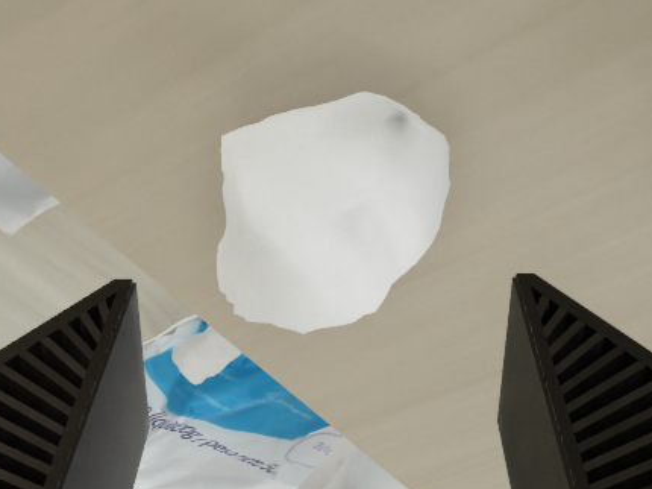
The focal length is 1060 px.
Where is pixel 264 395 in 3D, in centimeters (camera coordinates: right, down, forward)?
(-3.7, 9.1, 64.4)

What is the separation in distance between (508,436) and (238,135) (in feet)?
0.206

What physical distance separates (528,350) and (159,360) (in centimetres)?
50.2

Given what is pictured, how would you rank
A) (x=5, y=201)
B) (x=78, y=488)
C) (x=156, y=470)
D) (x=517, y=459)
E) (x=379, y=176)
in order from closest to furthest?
(x=78, y=488) < (x=517, y=459) < (x=379, y=176) < (x=5, y=201) < (x=156, y=470)

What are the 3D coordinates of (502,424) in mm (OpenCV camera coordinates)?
(26, 26, 154)

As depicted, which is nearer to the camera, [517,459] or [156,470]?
[517,459]

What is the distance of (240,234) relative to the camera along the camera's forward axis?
0.179 metres

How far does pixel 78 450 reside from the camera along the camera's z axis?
119 millimetres

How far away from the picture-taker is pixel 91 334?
13.6cm

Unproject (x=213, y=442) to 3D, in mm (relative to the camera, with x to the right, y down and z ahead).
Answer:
(-74, 129, 697)

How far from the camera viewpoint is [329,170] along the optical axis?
163 millimetres

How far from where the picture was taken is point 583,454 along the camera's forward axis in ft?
0.381

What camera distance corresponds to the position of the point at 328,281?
176 millimetres

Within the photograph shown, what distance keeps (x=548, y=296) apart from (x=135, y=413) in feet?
0.194

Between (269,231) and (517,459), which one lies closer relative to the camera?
(517,459)

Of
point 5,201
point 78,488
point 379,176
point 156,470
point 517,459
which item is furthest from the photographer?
point 156,470

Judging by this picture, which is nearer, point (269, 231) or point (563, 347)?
point (563, 347)

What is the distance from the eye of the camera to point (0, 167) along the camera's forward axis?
484 millimetres

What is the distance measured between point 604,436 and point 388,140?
0.205ft

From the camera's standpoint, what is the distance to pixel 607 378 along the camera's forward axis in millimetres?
130

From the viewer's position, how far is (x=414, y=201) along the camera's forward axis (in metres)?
0.169
